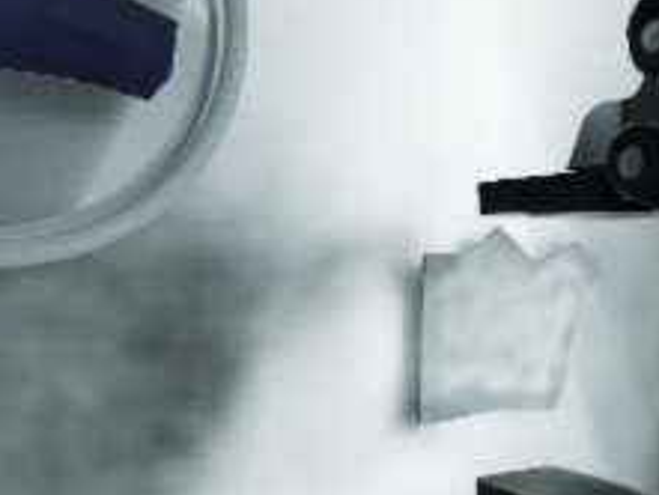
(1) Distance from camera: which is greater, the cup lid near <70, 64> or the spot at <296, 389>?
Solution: the spot at <296, 389>
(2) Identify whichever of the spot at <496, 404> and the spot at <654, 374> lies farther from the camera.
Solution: the spot at <654, 374>
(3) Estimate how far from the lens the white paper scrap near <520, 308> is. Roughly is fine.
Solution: approx. 20 centimetres
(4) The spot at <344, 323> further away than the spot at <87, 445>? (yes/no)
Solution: yes
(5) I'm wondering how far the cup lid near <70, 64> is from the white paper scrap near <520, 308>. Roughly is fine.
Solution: approx. 11 centimetres
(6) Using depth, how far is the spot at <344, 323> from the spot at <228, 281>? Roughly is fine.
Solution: approx. 3 centimetres
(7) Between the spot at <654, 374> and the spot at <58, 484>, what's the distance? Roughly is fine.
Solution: approx. 16 centimetres
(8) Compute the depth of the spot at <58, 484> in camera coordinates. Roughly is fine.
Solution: approx. 16 centimetres
